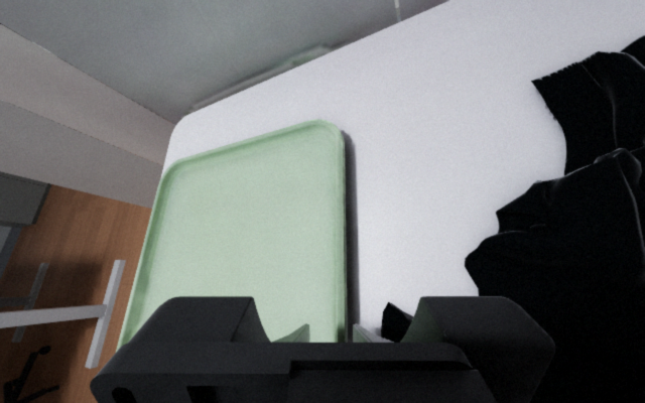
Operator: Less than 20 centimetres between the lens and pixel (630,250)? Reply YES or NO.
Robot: YES
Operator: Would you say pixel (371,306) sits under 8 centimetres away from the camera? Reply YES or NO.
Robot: NO
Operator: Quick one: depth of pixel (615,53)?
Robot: ~13 centimetres
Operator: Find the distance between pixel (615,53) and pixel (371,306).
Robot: ~21 centimetres
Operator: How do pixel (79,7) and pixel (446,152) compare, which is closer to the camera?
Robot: pixel (446,152)
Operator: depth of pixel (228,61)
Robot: ~30 centimetres
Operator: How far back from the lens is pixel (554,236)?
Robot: ~12 centimetres
